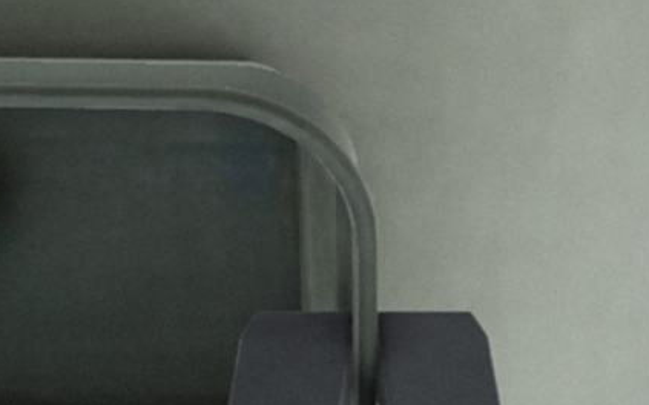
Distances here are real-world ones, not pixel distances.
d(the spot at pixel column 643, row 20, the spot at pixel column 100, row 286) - 0.120 m
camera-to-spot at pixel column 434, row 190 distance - 0.179 m
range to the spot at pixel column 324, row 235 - 0.155 m
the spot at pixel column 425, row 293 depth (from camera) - 0.190 m
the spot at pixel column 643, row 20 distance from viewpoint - 0.163 m
